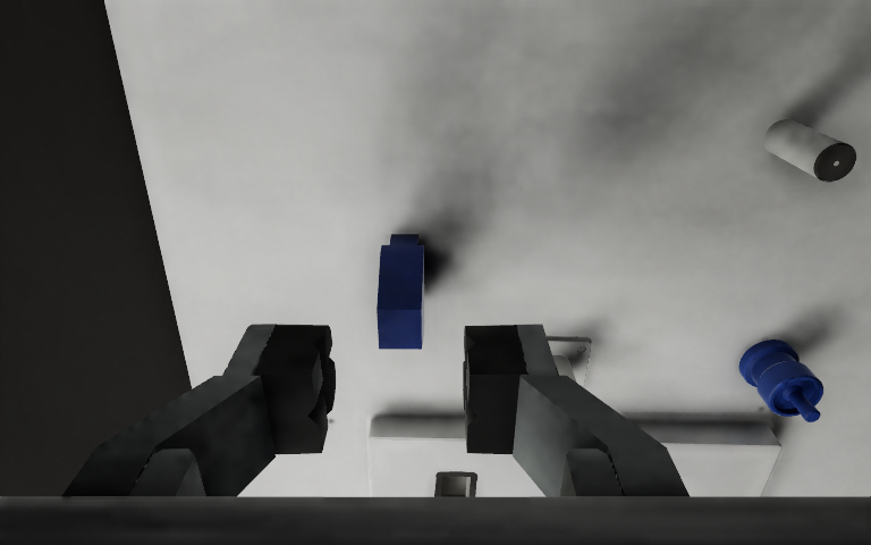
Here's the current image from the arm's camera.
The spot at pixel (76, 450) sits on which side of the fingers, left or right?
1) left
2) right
1)
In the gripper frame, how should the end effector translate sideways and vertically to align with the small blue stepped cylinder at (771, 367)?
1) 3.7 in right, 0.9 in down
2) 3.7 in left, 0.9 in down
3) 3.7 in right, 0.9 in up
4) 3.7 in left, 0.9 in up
1)
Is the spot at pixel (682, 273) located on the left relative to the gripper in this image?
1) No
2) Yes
1)
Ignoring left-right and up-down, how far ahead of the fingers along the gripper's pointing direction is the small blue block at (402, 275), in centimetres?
1.4 cm
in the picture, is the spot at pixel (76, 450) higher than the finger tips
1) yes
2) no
2)
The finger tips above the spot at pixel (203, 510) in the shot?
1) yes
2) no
1)
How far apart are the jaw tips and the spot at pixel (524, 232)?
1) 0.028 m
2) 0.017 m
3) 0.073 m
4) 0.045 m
4)
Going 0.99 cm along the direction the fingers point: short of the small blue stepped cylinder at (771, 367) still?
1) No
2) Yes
2)
